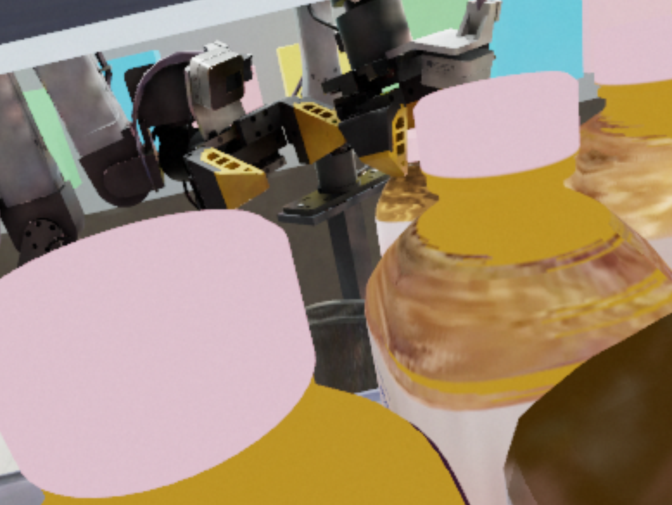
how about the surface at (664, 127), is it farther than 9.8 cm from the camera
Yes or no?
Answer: yes
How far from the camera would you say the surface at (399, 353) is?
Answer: 15 cm
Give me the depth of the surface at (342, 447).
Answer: 8 cm
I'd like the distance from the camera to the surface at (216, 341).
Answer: 6 cm
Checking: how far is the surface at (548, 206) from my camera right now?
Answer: 15 cm
